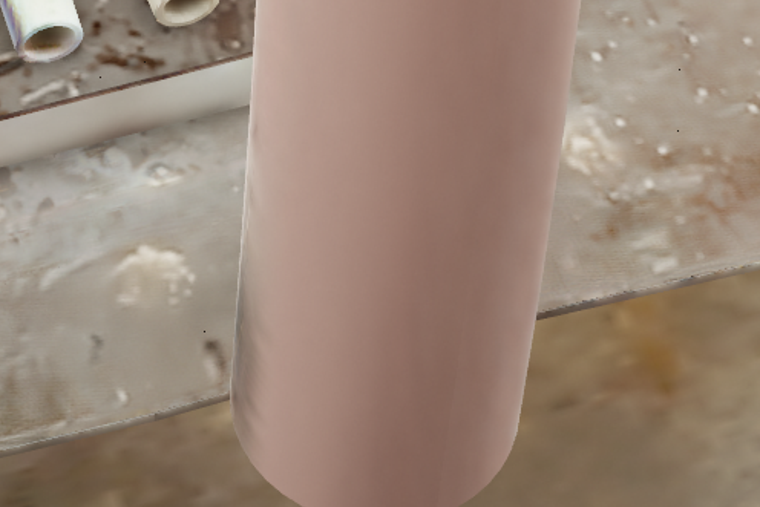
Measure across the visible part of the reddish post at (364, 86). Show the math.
Actual span ~ 8.7 cm
Edges: (251, 80), (568, 99)
Span in the image = sqrt((568 - 251)**2 + (99 - 80)**2) = 318 px
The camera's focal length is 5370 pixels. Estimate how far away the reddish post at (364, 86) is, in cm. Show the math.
Depth = focal length * actual span / span in the image = 5370 * 8.7 / 318 = 146.9 cm
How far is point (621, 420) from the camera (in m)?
2.53
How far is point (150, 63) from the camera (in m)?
1.71
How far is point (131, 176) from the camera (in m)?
1.68
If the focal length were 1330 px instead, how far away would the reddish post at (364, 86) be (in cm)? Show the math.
Depth = focal length * actual span / span in the image = 1330 * 8.7 / 318 = 36.4 cm
